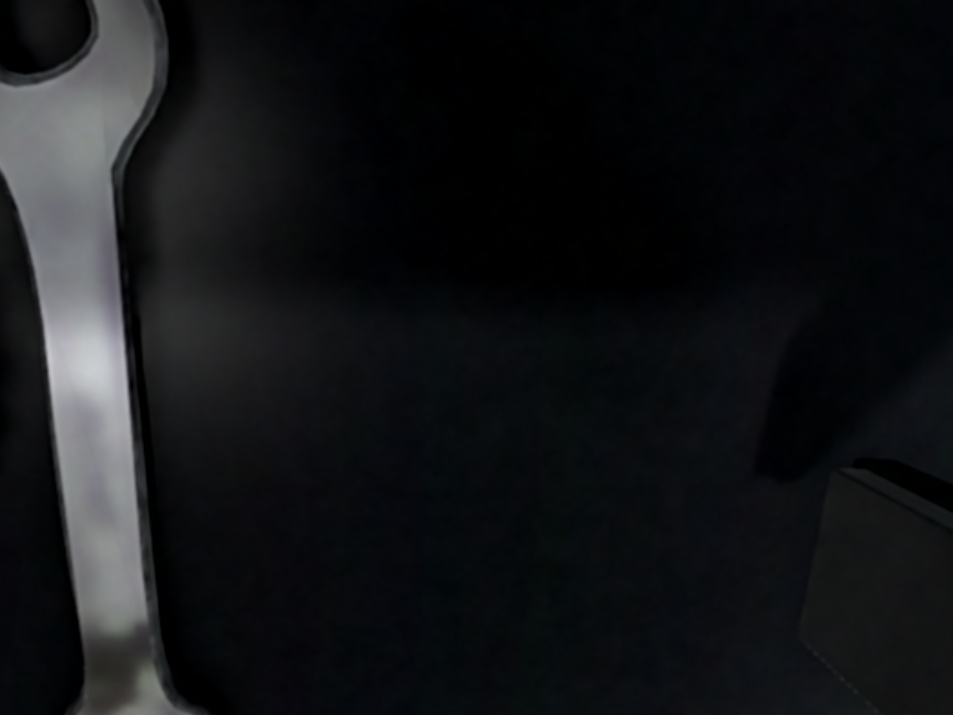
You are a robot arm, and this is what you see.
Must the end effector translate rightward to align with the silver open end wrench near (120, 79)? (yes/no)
No
